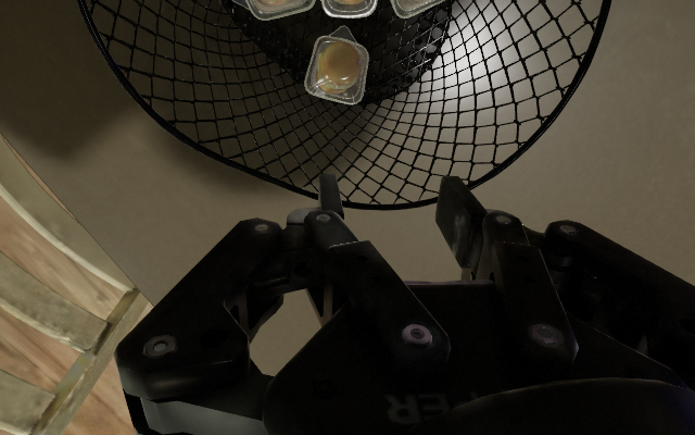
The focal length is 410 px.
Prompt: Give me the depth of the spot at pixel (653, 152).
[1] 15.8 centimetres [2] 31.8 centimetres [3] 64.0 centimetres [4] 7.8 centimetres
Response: 2

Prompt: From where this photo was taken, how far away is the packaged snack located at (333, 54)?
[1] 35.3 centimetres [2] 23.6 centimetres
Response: 2

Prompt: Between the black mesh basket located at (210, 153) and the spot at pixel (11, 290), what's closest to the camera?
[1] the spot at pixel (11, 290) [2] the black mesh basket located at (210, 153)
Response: 2

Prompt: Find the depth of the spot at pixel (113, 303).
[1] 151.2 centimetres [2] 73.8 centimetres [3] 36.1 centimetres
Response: 1

